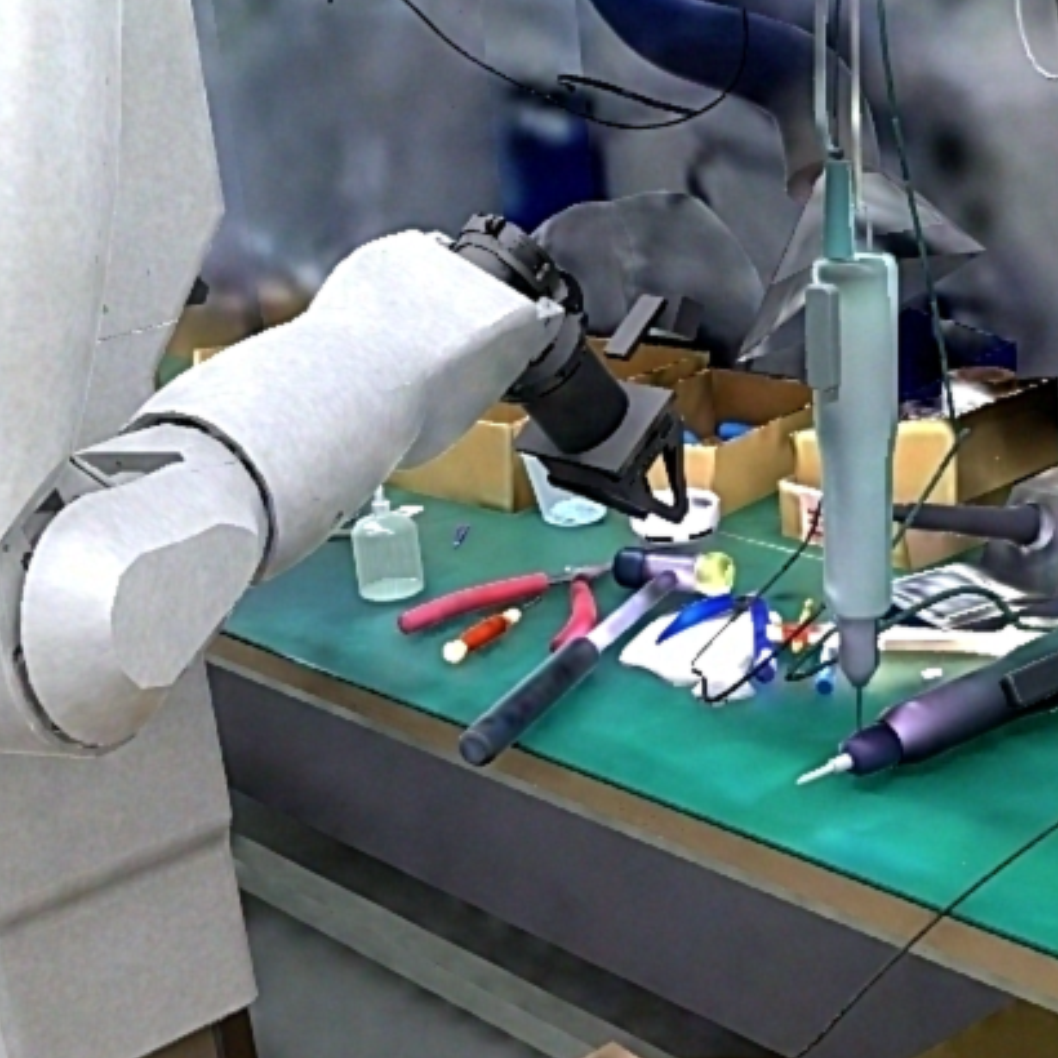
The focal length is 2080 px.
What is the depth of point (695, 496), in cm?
153.9
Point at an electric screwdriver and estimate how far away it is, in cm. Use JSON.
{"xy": [984, 708], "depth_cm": 113.7}
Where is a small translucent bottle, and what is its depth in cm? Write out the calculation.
Position in the image: (385, 563)
Endpoints: (381, 516), (394, 601)
Span in pixels = √((394 − 381)² + (601 − 516)²) = 86 px
Physical span ≈ 5.9 cm
Depth = focal length × physical span / span in pixels = 2080 × 5.9 / 86 = 142.7 cm
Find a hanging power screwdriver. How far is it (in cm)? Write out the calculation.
Position in the image: (860, 540)
Endpoints: (805, 321), (898, 321)
Span in pixels = 898 − 805 = 93 px
Physical span ≈ 4.5 cm
Depth = focal length × physical span / span in pixels = 2080 × 4.5 / 93 = 100.6 cm
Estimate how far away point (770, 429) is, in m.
1.577
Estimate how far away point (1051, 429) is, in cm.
145.1
